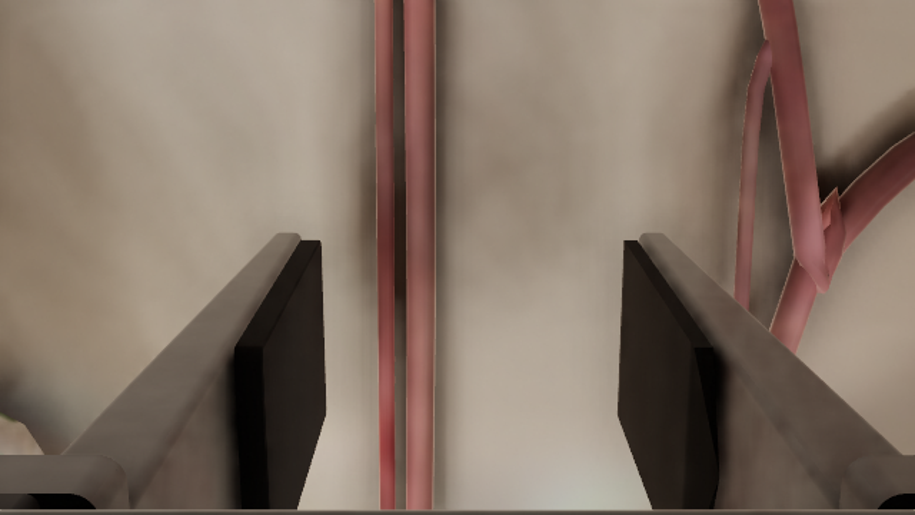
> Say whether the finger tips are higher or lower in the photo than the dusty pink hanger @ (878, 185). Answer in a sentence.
In the photo, the finger tips appear lower than the dusty pink hanger @ (878, 185).
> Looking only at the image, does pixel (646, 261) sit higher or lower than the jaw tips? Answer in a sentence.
In the image, pixel (646, 261) appears higher than the jaw tips.
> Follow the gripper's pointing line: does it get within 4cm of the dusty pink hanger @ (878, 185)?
No
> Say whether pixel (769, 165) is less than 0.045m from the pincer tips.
No
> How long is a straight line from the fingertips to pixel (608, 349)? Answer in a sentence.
Measured at the fingertips, my distance to pixel (608, 349) is 3.4cm.
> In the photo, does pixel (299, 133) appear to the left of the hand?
Yes
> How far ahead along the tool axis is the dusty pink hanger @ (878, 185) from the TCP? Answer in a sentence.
The approach-axis offset between the TCP and the dusty pink hanger @ (878, 185) is 1.3cm.
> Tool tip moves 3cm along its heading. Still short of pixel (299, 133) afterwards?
No
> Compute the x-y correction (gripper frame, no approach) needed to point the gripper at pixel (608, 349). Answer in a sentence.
In the gripper's frame, pointing the fingers straight at pixel (608, 349) calls for a shift of 2.4cm to the right and 1.0cm down.
